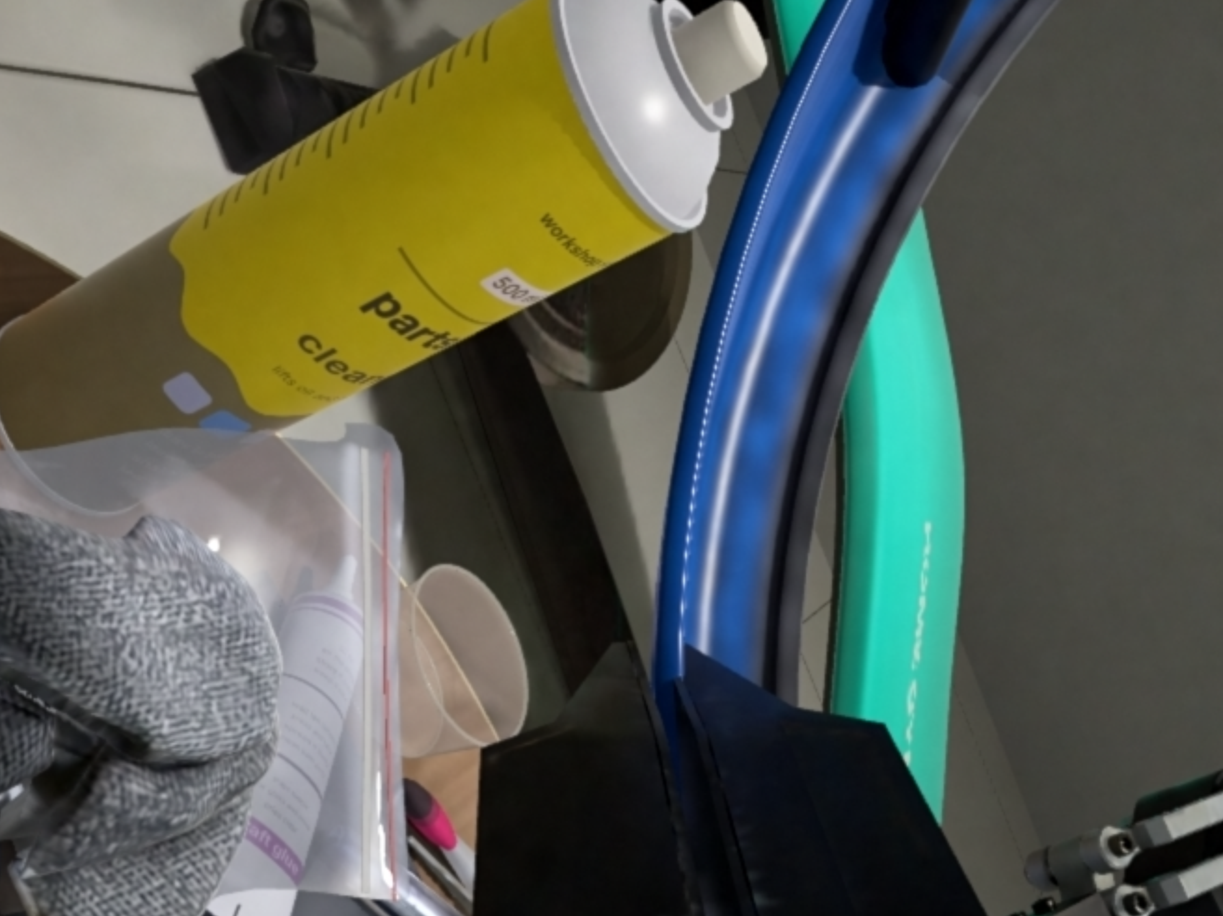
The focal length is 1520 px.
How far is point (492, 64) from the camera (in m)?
0.35
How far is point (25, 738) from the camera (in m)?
0.32
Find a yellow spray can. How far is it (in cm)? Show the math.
Location: (207, 332)
Endpoints: (314, 133), (449, 346)
Size in pixels = √((449 − 314)² + (346 − 133)²) = 252 px
Real size ≈ 6.2 cm
Distance = focal length × real size / size in pixels = 1520 × 6.2 / 252 = 37.4 cm
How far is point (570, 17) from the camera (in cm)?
34.2
